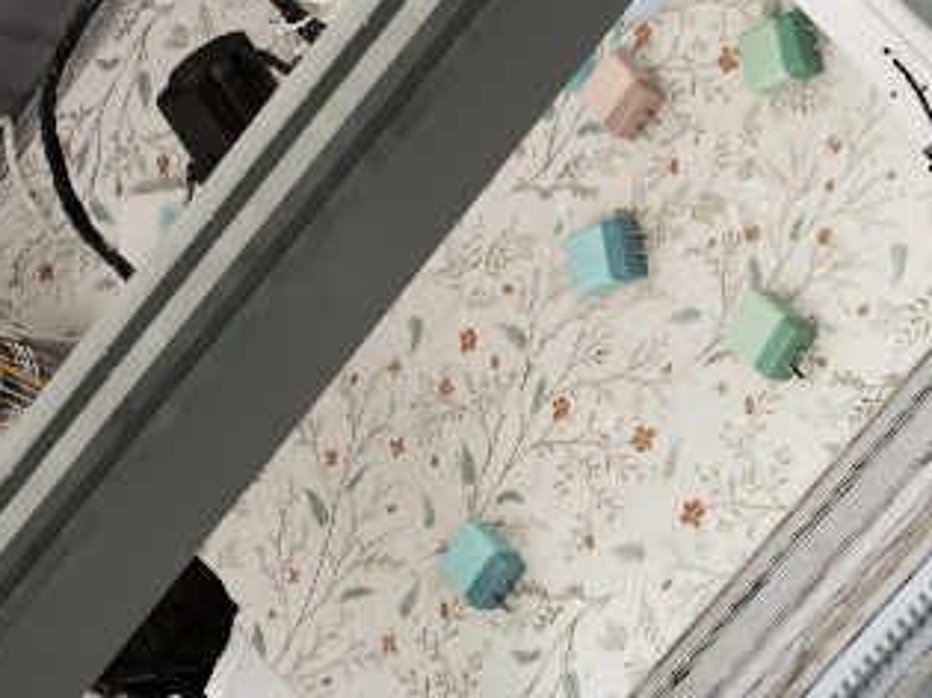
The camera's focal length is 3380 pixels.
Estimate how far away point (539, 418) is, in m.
2.242
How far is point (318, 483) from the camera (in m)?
2.358
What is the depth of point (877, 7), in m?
1.848
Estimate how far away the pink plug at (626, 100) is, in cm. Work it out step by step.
True span ≈ 5.2 cm
Opposite edges: (594, 68), (650, 124)
Span in the image = √((650 - 594)² + (124 - 68)²) = 79 px
Distance from the camera = focal length · true span / span in the image = 3380 · 5.2 / 79 = 222.5 cm
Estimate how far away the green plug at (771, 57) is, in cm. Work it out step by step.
True span ≈ 5.1 cm
Opposite edges: (742, 70), (815, 38)
Span in the image = √((815 - 742)² + (70 - 38)²) = 80 px
Distance from the camera = focal length · true span / span in the image = 3380 · 5.1 / 80 = 215.5 cm
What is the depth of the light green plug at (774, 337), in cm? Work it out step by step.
True span ≈ 5.2 cm
Opposite edges: (741, 304), (800, 363)
Span in the image = √((800 - 741)² + (363 - 304)²) = 83 px
Distance from the camera = focal length · true span / span in the image = 3380 · 5.2 / 83 = 211.8 cm
